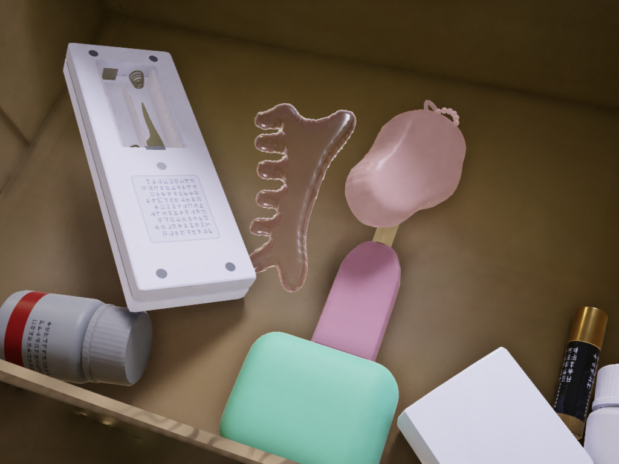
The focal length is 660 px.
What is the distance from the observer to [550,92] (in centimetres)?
27.3

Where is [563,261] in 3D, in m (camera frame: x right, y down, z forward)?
(0.093, 0.011, 0.242)

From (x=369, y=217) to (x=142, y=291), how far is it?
8.1 cm

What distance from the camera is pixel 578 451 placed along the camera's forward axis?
190 mm

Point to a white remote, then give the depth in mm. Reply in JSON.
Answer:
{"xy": [151, 229], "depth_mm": 232}

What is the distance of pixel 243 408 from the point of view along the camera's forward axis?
21.1 cm

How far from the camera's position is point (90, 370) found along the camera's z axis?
0.728ft

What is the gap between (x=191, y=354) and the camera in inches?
9.56

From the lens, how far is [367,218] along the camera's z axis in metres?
0.231

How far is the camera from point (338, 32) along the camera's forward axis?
0.284 m

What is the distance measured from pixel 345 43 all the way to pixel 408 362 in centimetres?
14.2

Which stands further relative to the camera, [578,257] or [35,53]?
[35,53]

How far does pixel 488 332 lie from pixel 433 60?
0.119m

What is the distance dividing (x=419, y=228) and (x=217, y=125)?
101 mm

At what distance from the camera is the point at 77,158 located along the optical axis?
293mm

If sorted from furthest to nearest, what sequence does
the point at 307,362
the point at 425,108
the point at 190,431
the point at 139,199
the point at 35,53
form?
1. the point at 35,53
2. the point at 425,108
3. the point at 139,199
4. the point at 307,362
5. the point at 190,431

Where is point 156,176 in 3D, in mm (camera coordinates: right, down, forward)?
(-58, -21, 248)

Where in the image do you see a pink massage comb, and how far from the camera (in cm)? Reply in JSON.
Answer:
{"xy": [283, 229], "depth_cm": 25.2}

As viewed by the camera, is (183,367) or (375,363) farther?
(183,367)

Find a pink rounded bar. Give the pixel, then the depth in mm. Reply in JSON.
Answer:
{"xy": [357, 334], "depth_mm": 228}

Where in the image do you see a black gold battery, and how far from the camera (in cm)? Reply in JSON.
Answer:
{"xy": [570, 399], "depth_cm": 21.0}
